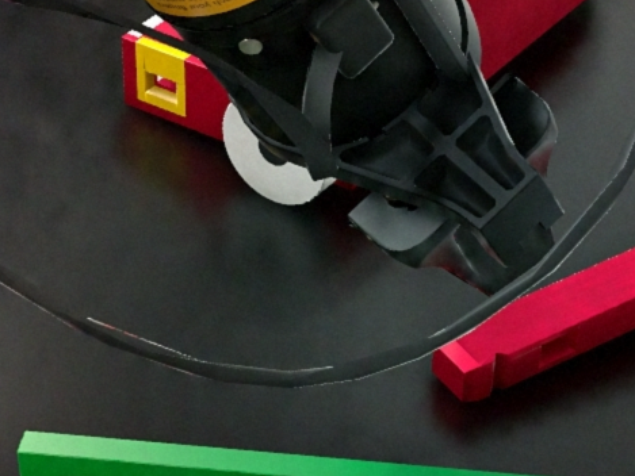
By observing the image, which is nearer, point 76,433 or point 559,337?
point 76,433

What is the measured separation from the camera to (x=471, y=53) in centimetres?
52.9

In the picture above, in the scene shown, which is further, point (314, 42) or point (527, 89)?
point (527, 89)

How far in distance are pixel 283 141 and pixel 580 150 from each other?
0.733ft

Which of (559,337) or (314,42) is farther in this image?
(559,337)

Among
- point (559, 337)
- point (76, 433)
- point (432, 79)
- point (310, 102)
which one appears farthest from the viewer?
point (559, 337)

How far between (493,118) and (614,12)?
0.311 m

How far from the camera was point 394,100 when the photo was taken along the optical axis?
0.524 m

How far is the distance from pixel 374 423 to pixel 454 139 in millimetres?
132

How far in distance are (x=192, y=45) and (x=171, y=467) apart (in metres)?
0.109

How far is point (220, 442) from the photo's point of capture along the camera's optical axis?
24.03 inches

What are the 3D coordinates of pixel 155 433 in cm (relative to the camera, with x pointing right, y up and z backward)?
(-4.5, -5.5, -61.1)

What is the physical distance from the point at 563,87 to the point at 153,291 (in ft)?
0.615

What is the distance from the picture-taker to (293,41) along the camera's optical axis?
1.634ft

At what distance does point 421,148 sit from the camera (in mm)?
524

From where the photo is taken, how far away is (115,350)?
63.8 centimetres

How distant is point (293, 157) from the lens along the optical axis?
0.538 metres

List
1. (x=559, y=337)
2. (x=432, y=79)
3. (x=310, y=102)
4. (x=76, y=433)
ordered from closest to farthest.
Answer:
(x=310, y=102)
(x=432, y=79)
(x=76, y=433)
(x=559, y=337)

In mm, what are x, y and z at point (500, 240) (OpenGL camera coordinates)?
(42, 0, -505)

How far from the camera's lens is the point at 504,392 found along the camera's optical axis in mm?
637

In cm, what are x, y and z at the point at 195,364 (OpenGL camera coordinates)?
(-2.4, -2.5, -43.6)

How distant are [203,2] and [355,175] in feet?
0.214

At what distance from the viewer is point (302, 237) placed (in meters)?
0.688
